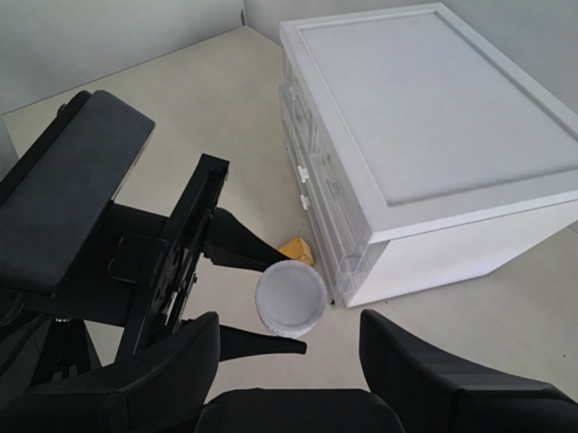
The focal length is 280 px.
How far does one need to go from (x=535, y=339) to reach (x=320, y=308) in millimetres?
426

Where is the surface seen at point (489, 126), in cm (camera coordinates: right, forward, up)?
(19.7, 27.1, 8.8)

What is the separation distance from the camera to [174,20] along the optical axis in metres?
0.746

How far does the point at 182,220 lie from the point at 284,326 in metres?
0.077

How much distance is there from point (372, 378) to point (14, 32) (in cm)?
89.4

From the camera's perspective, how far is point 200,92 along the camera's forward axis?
69.1cm

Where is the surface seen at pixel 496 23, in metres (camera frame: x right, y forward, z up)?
(0.300, 0.399, 0.279)

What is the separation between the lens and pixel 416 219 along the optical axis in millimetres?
212

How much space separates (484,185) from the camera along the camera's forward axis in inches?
9.14

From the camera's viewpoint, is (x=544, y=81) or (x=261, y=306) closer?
(x=261, y=306)

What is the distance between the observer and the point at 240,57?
2.543ft

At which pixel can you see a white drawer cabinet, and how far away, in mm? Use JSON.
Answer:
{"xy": [443, 189], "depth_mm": 231}

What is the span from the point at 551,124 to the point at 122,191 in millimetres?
632

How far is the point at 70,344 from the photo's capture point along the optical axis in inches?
24.92

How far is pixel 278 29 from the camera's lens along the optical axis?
770 mm

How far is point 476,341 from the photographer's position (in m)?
0.379

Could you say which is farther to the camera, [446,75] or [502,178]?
[446,75]

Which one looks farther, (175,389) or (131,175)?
(131,175)
